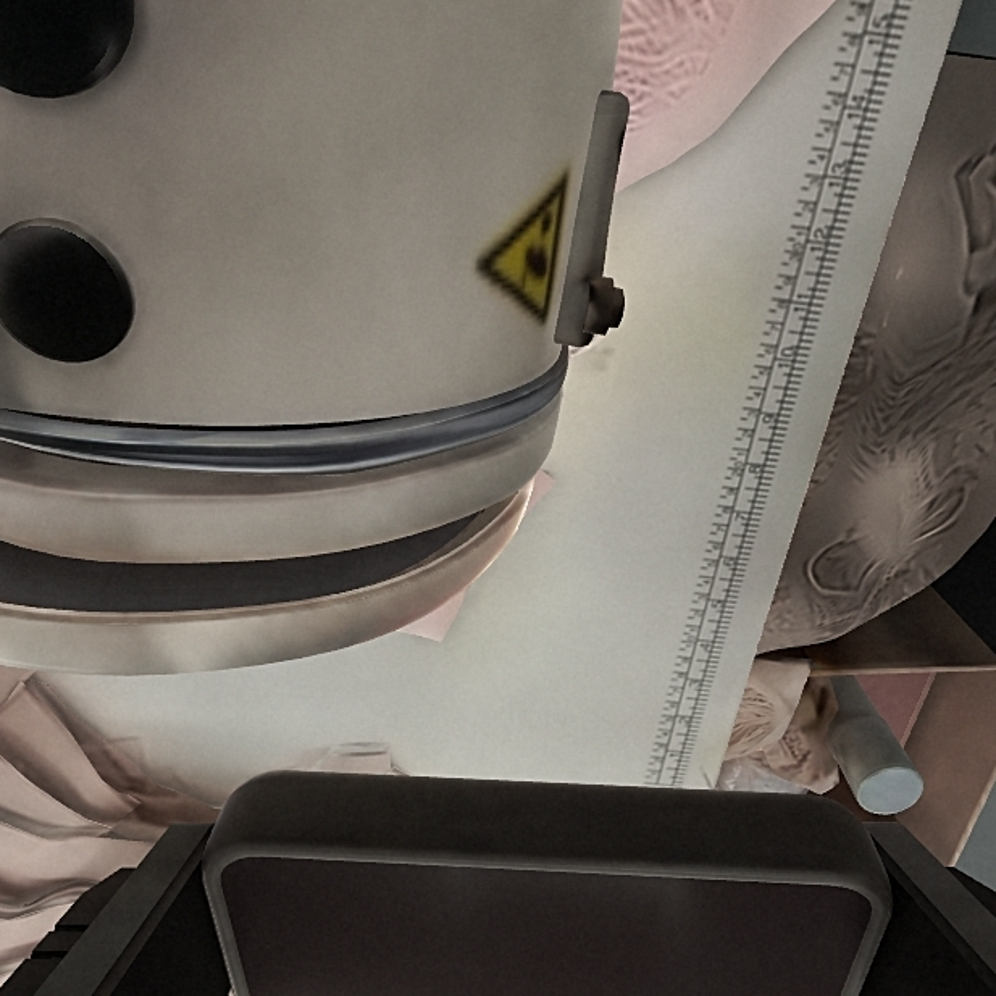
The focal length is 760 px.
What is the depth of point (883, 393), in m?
0.455
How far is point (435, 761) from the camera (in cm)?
43.0
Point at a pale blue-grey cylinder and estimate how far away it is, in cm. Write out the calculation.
Position in the image: (875, 769)
Edge pixels: (836, 761), (889, 728)
Size in pixels = sqrt((889 - 836)^2 + (761 - 728)^2) = 62 px
Actual size: about 6.2 cm
Distance from the camera = focal length * actual size / size in pixels = 760 * 6.2 / 62 = 76.0 cm
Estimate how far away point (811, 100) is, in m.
0.293
